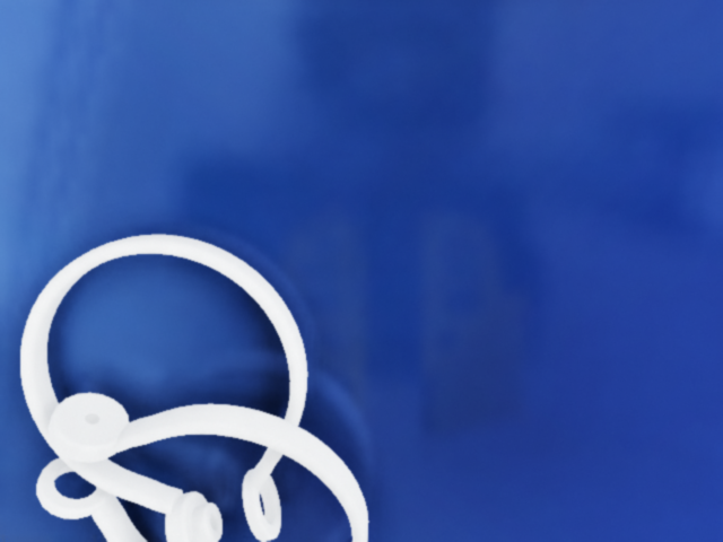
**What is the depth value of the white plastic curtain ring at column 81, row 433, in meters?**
Measured from the camera, the white plastic curtain ring at column 81, row 433 is 0.098m away.

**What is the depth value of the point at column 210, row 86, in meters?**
Measured from the camera, the point at column 210, row 86 is 0.094m away.

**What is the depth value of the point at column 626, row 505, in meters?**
Measured from the camera, the point at column 626, row 505 is 0.112m away.

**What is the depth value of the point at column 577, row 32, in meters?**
Measured from the camera, the point at column 577, row 32 is 0.089m away.

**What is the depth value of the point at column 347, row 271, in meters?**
Measured from the camera, the point at column 347, row 271 is 0.101m away.

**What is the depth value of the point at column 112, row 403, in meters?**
Measured from the camera, the point at column 112, row 403 is 0.105m away.

